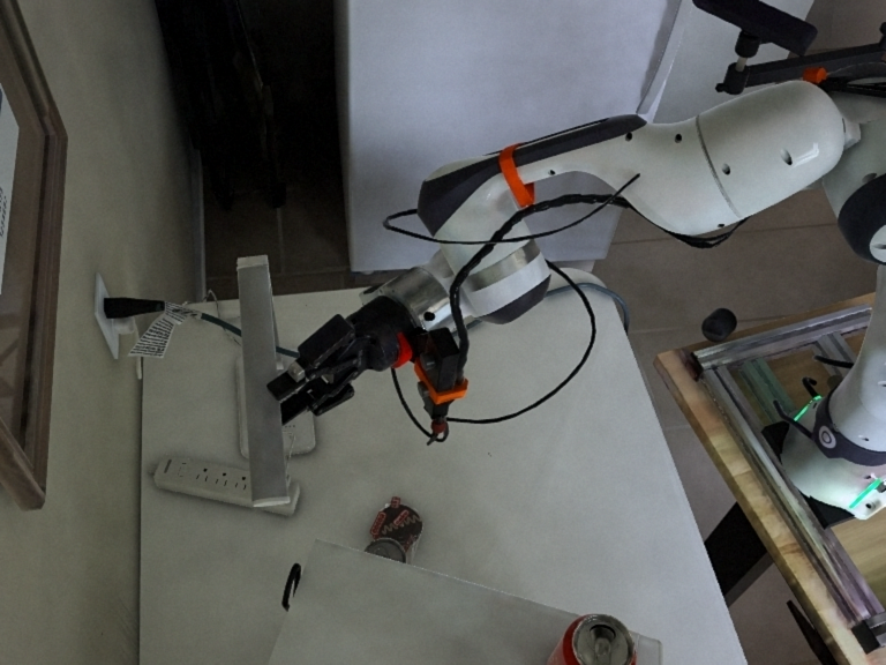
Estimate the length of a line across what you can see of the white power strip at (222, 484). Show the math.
Actual size ≈ 4.7 cm
Edges: (219, 499), (226, 466)
Size in the image = sqrt((226 - 219)^2 + (499 - 466)^2) = 34 px
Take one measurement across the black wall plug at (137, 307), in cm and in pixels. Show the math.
Actual size ≈ 7.8 cm
Edges: (103, 307), (164, 307)
Size in the image = 164 - 103 = 61 px
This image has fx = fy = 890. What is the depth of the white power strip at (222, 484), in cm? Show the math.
Depth = focal length * actual size / size in the image = 890 * 4.7 / 34 = 123.0 cm
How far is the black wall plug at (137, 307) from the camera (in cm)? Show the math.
Depth = focal length * actual size / size in the image = 890 * 7.8 / 61 = 113.8 cm
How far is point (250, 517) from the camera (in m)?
1.268
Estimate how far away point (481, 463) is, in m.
1.348
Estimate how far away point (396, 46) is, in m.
1.816
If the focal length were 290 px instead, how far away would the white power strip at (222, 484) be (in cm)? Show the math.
Depth = focal length * actual size / size in the image = 290 * 4.7 / 34 = 40.1 cm
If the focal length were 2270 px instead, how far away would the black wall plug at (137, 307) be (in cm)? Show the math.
Depth = focal length * actual size / size in the image = 2270 * 7.8 / 61 = 290.3 cm
